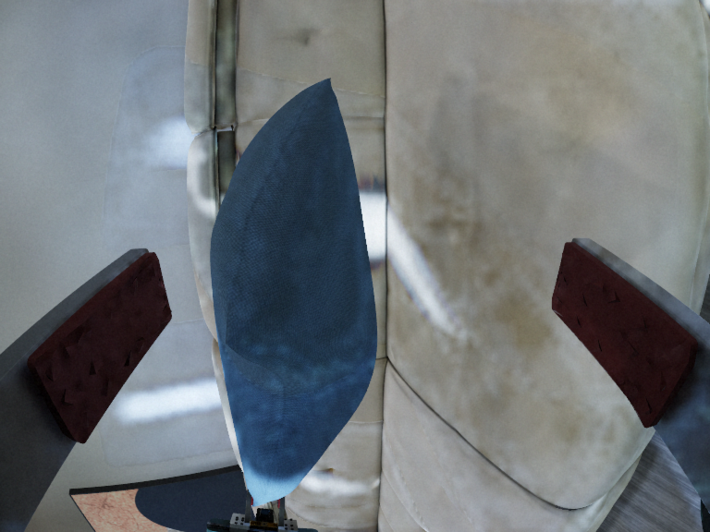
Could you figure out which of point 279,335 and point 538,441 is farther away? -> Point 538,441 is further.
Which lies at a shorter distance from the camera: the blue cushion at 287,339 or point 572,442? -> The blue cushion at 287,339, by the look of it.
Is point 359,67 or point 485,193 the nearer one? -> That would be point 485,193.
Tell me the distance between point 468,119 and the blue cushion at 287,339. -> That's roughly 48.6 cm.
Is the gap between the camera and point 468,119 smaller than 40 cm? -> no
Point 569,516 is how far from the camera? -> It's roughly 43.1 cm from the lens.
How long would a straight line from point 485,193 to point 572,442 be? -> My estimate is 39.8 cm.
